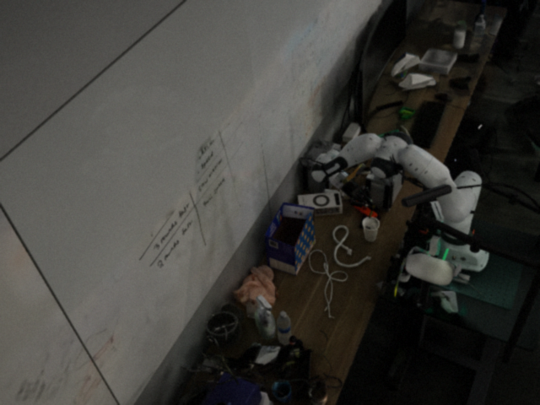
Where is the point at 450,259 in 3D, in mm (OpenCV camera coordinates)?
(775, 245, 2494)

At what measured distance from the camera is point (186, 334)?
8.008 feet

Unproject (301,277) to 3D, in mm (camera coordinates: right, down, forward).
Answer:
(155, 365, 2831)

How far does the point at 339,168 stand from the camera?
2.54 m

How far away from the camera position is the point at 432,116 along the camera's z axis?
11.770 feet

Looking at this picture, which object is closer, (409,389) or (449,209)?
(449,209)

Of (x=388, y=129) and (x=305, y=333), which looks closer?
(x=305, y=333)

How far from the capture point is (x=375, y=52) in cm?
358.6

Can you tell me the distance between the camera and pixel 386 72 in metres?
4.00

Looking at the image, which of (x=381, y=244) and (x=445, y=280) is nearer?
(x=445, y=280)

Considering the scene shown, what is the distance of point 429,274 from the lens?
228.9 centimetres

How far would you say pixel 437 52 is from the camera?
13.190 feet

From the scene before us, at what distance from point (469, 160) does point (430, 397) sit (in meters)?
1.73

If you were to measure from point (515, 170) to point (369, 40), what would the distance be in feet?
4.93

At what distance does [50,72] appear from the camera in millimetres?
1399

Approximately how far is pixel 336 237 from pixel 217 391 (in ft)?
3.66

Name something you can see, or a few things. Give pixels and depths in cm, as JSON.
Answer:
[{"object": "cup", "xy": [375, 223], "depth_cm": 292.8}, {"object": "keyboard", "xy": [422, 131], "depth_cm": 349.9}, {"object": "pink cloth", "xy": [251, 288], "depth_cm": 267.4}, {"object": "white rounded cylinder", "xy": [418, 263], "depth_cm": 230.7}, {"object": "blue box", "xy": [288, 242], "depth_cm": 299.0}]

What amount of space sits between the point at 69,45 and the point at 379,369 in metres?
2.36
